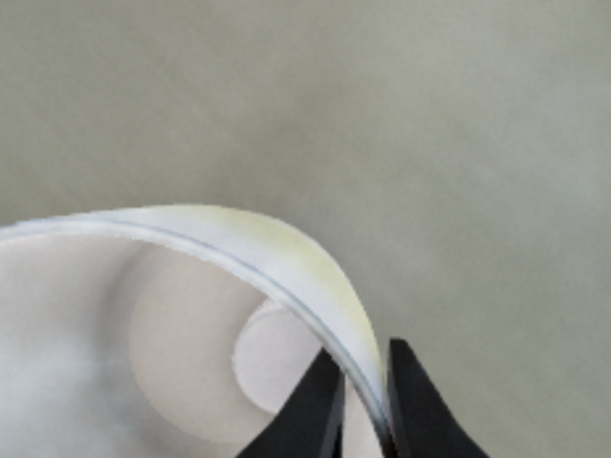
Q1. Compute the norm of the vector from the surface at (325, 377) to the surface at (280, 425).
A1. 1.6 centimetres

Q2. More than 30 centimetres between the camera and the surface at (185, 277)?
A2. no

Q3. Does the surface at (325, 377) lie farther from the camera than the surface at (106, 451)?
A3. no

Q4. For the surface at (127, 438) and the surface at (280, 425), which is farther from the camera?
A4. the surface at (127, 438)

